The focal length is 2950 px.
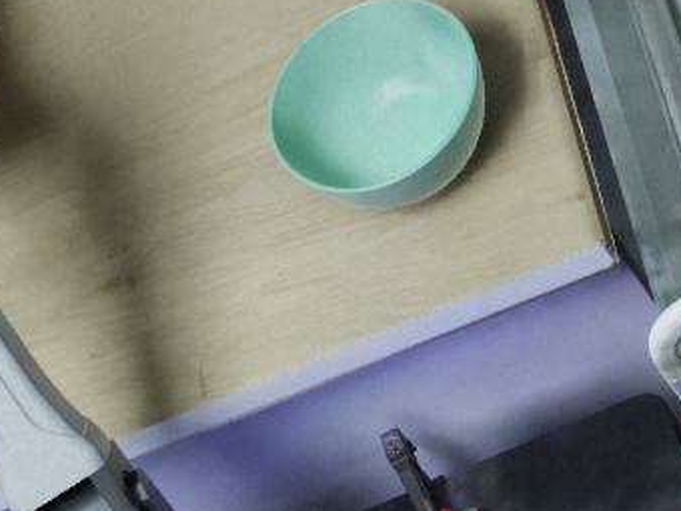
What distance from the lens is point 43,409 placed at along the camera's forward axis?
5.795 ft

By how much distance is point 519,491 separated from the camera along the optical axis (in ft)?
6.638

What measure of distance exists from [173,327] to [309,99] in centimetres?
18.0

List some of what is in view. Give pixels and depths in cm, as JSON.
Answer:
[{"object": "green bowl", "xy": [389, 115], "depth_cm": 200.4}]

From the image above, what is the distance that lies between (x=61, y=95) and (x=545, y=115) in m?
0.388

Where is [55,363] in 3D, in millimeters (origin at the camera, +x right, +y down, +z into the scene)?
(-196, 74, 2028)

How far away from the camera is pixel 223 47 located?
6.901ft

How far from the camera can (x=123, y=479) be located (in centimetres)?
179.0

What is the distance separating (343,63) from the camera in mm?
1998

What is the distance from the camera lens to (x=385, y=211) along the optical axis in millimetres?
1975

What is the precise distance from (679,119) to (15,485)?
1.621 ft

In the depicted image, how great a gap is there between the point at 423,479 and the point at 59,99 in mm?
391

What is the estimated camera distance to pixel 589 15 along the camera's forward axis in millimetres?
1988

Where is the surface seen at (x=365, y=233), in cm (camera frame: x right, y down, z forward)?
(1.7, -1.5, 197.3)

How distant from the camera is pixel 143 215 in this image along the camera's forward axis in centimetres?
205.9
